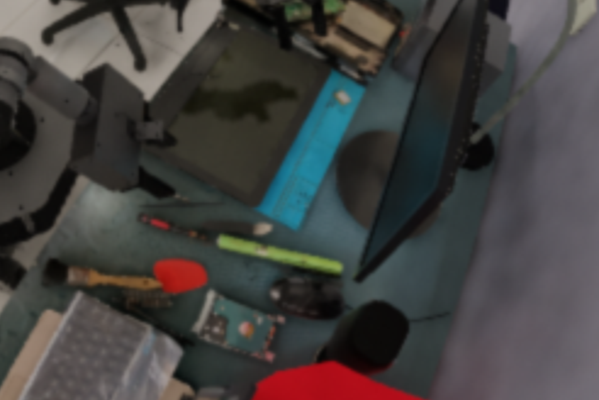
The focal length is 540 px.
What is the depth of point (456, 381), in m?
0.77
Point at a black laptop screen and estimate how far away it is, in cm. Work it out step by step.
Pixel: (217, 135)
Edge pixels: (199, 85), (284, 132)
Size in the image = sqrt((284 - 199)**2 + (132 - 85)**2) = 97 px
Real size ~ 18.1 cm
Distance = focal length * real size / size in the image = 540 * 18.1 / 97 = 100.8 cm
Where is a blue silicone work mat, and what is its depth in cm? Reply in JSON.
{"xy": [322, 145], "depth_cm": 99.1}
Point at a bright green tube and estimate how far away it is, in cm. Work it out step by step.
Pixel: (325, 269)
Edge pixels: (217, 243), (340, 272)
Size in the image = sqrt((340 - 217)**2 + (272 - 243)**2) = 126 px
Real size ~ 20.8 cm
Distance = focal length * real size / size in the image = 540 * 20.8 / 126 = 89.1 cm
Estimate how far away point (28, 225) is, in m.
1.38
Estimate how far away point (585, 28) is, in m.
0.91
